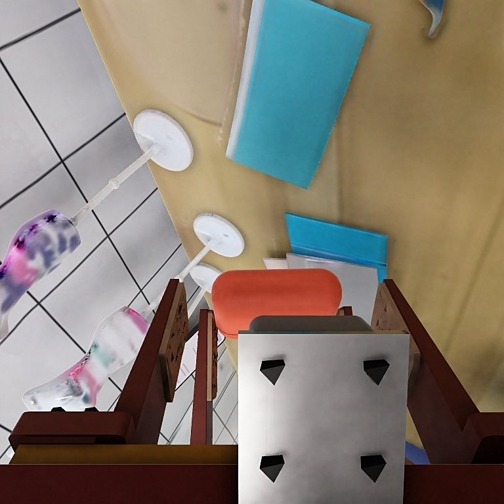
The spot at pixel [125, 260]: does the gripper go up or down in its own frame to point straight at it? To aim directly at the spot at pixel [125, 260], the end effector must shift, in its own frame, down.
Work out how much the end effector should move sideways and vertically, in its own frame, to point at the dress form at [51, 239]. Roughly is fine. Move the gripper 15 centimeters to the left and 3 centimeters down.
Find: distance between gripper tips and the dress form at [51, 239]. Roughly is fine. 19 centimeters, roughly.
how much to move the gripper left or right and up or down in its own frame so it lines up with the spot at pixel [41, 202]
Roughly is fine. In the gripper frame, pointing the fingers straight at the spot at pixel [41, 202] calls for a shift of 20 centimeters to the left and 4 centimeters down.
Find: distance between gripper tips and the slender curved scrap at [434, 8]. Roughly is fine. 17 centimeters, roughly.
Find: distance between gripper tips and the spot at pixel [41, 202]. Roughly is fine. 30 centimeters, roughly.
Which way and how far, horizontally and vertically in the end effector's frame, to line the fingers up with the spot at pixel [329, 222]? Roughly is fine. In the tool frame, pointing the fingers straight at the spot at pixel [329, 222] calls for a shift of 6 centimeters to the right and 5 centimeters down.
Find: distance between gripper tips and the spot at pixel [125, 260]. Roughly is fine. 36 centimeters, roughly.
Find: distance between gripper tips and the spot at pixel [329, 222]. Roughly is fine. 21 centimeters, roughly.
